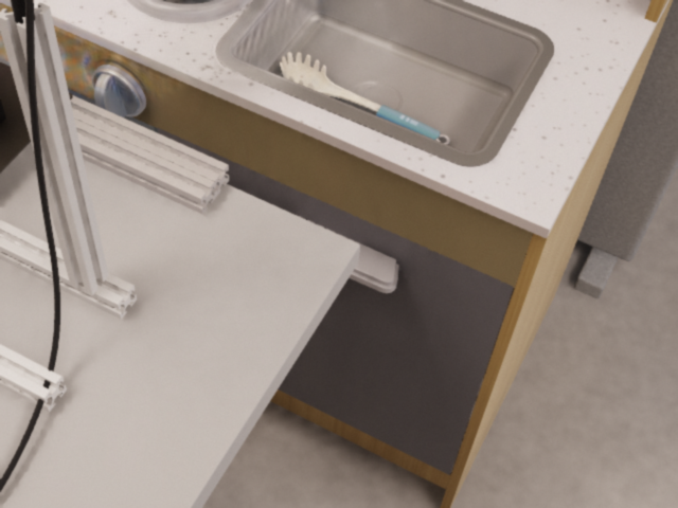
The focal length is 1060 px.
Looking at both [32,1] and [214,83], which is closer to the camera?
[32,1]

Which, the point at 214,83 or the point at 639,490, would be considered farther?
the point at 639,490

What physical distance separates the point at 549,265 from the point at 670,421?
0.494 metres

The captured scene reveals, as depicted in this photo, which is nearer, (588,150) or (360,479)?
(588,150)

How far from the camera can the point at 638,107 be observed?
131.8cm

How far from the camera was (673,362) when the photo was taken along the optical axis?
1.480 metres

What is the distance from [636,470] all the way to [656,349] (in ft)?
0.635

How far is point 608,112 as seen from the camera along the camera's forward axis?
91.6 cm

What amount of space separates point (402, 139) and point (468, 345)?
0.243m

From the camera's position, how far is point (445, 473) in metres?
1.248

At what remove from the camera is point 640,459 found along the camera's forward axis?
1.390 metres

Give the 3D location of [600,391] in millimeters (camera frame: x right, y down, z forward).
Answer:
(358, 188, 1447)

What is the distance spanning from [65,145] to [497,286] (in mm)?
433

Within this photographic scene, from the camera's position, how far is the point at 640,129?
4.404 feet

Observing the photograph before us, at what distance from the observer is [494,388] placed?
1.081 m

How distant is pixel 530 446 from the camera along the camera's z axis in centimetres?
139.3

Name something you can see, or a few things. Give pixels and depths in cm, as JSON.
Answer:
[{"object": "panel knob", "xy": [121, 95], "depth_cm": 97.9}]

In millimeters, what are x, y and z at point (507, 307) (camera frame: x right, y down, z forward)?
(154, 49, 961)
